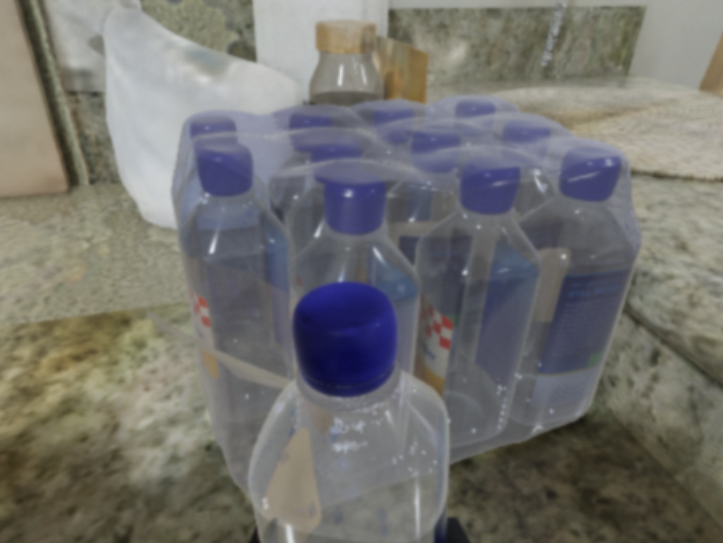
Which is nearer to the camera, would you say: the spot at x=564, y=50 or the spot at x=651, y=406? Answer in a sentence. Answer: Comparing how far the spot at x=564, y=50 and the spot at x=651, y=406 are from the camera, the nearer is the spot at x=651, y=406.
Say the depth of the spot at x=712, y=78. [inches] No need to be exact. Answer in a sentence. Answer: Measured from the camera, the spot at x=712, y=78 is 32 inches away.
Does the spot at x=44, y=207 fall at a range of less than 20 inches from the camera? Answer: nope
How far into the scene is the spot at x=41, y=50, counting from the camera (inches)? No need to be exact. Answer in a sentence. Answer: The distance between the camera and the spot at x=41, y=50 comes out to 24 inches.
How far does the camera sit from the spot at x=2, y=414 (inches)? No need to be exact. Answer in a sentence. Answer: The range from the camera to the spot at x=2, y=414 is 13 inches.
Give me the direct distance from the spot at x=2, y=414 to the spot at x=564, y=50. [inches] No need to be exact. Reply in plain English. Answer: Straight-line distance, the spot at x=2, y=414 to the spot at x=564, y=50: 35 inches.
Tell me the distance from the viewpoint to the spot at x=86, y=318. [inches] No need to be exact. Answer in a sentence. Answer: The depth of the spot at x=86, y=318 is 17 inches.
